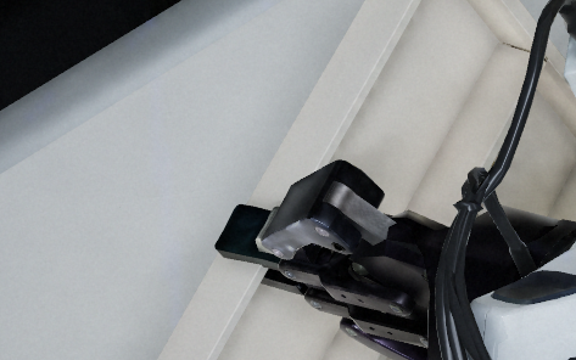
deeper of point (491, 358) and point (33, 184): point (33, 184)
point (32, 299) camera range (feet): 4.9
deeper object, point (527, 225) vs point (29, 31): point (29, 31)
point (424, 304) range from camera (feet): 4.0
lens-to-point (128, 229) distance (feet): 5.0
